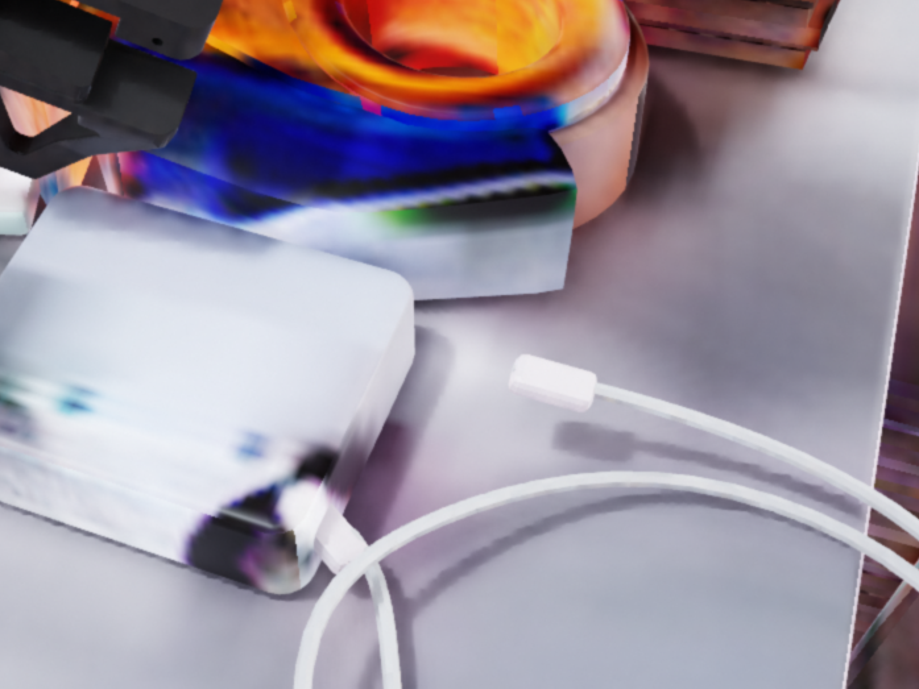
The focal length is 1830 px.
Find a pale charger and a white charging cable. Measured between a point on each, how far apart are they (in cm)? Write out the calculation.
Pale charger: at (166, 365), depth ≈ 42.5 cm
White charging cable: at (339, 543), depth ≈ 40.5 cm
Difference in the image plane ≈ 5.5 cm
Depth difference = 42.5 − 40.5 = 2.0 cm
Distance = √(difference in the image plane² + depth difference²) = √(5.5² + 2.0²) = 5.9 cm
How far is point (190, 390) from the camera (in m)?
0.420
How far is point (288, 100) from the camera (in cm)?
45.5
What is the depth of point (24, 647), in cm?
41.0
